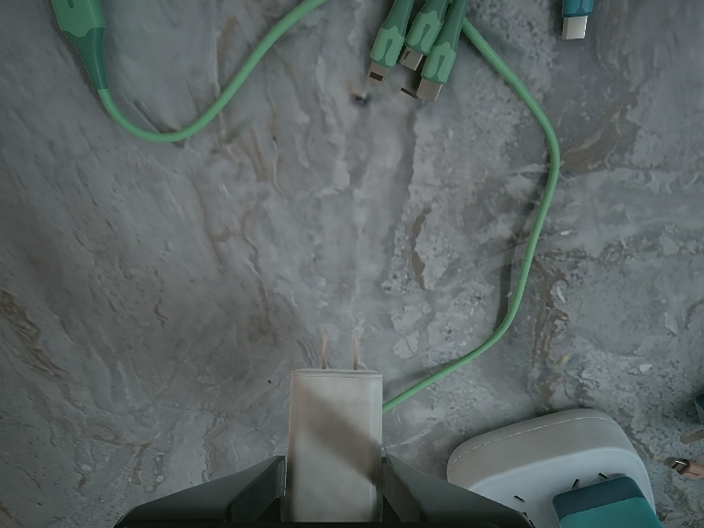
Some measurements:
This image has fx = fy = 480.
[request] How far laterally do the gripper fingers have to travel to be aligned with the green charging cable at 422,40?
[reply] 1.2 inches right.
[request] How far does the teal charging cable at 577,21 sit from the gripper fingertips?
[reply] Around 7.0 inches.
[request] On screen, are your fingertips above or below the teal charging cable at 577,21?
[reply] Below.
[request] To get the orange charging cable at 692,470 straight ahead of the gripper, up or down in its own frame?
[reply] Down.
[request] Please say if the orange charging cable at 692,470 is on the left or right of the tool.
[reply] Right.
